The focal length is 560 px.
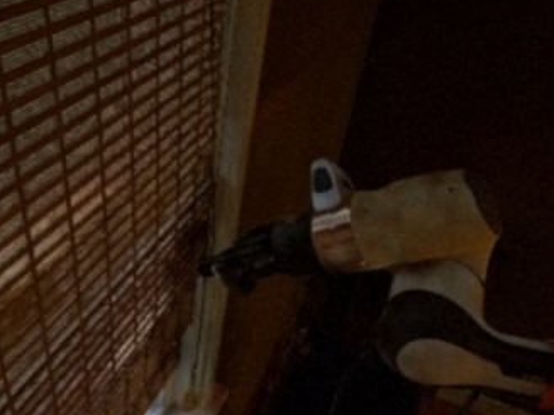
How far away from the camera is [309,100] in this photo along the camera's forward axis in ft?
3.977

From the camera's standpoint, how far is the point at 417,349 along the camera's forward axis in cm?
52.7

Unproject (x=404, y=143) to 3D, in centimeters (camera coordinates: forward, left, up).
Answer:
(199.2, -43.3, 21.7)

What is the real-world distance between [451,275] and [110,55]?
0.384 m

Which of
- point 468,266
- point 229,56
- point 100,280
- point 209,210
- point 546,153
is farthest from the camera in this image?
point 546,153

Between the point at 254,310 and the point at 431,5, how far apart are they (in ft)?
3.491

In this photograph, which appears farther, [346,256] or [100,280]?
[346,256]

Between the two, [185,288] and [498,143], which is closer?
[185,288]

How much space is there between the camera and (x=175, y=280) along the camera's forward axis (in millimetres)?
755

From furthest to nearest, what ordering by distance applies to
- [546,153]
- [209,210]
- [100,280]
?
[546,153] → [209,210] → [100,280]

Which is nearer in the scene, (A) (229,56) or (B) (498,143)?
(A) (229,56)

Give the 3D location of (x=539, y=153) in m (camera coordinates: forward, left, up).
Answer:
(1.867, -0.831, 0.168)

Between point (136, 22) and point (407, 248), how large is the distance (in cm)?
33.3

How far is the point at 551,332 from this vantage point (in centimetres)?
216.8

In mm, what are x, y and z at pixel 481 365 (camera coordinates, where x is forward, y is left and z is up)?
(528, -190, -147)

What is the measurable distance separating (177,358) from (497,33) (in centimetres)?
135.9

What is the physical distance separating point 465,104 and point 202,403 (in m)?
1.294

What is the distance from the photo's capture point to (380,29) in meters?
1.838

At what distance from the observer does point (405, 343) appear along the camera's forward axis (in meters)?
0.530

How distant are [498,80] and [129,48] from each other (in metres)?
1.558

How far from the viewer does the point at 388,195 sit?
1.920 ft

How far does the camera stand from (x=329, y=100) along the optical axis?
4.816ft

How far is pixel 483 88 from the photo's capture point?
1.826 m
